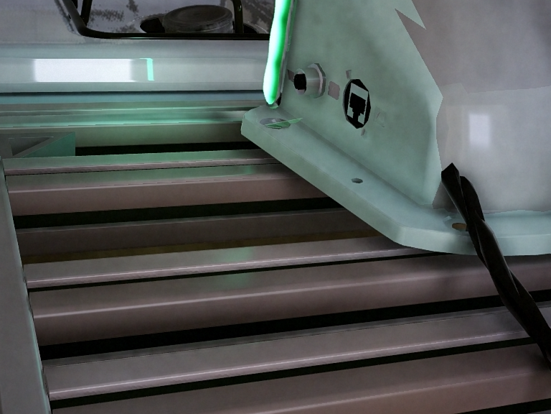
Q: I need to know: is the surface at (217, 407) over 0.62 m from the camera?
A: Nope.
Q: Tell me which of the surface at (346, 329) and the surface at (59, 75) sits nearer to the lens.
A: The surface at (346, 329).
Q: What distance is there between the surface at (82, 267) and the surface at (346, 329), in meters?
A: 0.111 m.
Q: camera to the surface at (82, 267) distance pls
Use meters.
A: 0.343 m.
